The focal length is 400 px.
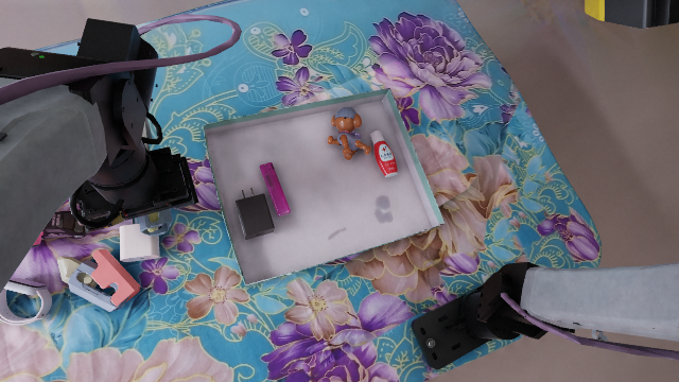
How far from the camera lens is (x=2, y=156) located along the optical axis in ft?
0.591

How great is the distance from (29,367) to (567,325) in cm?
59.3

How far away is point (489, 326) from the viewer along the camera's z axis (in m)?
0.511

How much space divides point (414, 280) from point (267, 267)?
213 mm

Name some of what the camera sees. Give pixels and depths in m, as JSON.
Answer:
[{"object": "small red bottle", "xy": [385, 167], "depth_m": 0.617}, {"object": "black charger plug", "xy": [254, 219], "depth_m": 0.538}, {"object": "purple lighter", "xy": [271, 180], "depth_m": 0.578}, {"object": "white charger plug", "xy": [128, 248], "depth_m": 0.498}]

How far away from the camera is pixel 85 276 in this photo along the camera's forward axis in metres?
0.491

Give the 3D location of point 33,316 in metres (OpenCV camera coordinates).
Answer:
(-0.362, 0.149, 0.476)

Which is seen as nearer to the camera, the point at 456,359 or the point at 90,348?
the point at 90,348

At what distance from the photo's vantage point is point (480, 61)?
0.741 meters

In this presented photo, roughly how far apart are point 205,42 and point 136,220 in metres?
0.292

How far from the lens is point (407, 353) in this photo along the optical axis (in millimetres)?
555

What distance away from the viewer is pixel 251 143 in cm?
60.1

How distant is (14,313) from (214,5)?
1.694ft

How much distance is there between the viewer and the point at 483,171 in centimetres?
67.0

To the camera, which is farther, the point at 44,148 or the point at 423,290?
the point at 423,290

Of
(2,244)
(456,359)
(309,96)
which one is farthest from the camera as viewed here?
(309,96)

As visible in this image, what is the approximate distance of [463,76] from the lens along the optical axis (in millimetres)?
722

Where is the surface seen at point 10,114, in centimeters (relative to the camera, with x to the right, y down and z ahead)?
(-16.5, -3.9, 20.2)
